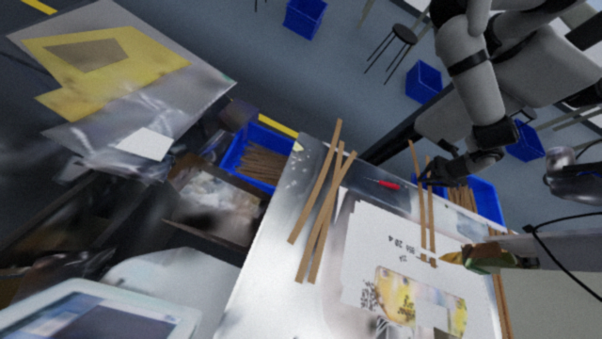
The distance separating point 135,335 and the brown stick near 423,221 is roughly 696 mm.
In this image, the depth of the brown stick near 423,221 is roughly 563 mm.
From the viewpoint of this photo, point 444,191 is 996 mm away.
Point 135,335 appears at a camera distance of 288 mm.
